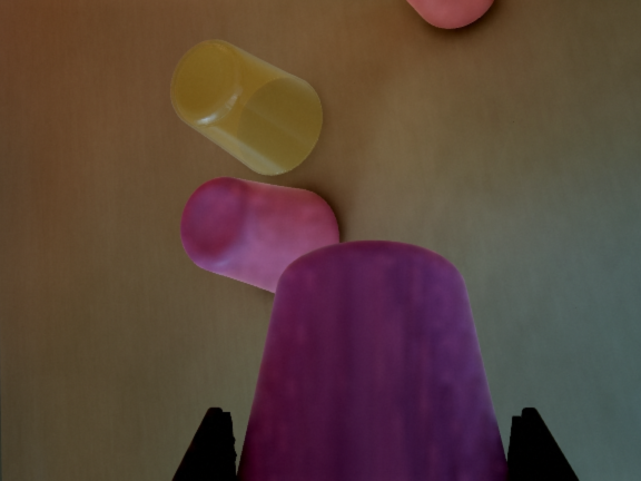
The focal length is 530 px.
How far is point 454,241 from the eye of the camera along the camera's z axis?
1.040ft

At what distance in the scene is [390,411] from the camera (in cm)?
10.9

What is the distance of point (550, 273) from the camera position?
0.945ft

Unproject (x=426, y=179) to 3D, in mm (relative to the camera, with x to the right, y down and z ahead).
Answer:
(67, -38, 331)

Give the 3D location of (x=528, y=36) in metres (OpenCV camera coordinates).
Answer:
(0.125, -0.123, 0.312)

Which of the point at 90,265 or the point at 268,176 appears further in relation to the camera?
the point at 90,265

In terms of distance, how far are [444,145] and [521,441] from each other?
9.05 inches

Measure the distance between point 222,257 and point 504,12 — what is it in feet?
0.744

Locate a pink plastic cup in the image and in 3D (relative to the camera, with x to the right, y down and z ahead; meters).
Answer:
[234,245], at (-0.046, 0.003, 0.290)

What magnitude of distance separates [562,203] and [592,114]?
0.173 ft

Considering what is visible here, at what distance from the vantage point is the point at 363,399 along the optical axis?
111 mm

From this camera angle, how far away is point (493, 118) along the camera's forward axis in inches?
12.42

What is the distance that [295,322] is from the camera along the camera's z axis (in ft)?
0.423

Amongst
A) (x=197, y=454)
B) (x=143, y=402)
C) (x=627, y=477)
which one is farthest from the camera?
(x=143, y=402)

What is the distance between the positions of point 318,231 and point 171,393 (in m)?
0.177

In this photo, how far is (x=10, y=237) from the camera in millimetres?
525

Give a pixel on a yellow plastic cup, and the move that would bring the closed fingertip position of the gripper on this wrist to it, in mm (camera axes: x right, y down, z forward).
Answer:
(258, 105), offset (-51, -139, 181)

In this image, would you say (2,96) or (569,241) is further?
(2,96)

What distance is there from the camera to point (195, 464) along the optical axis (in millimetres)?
122
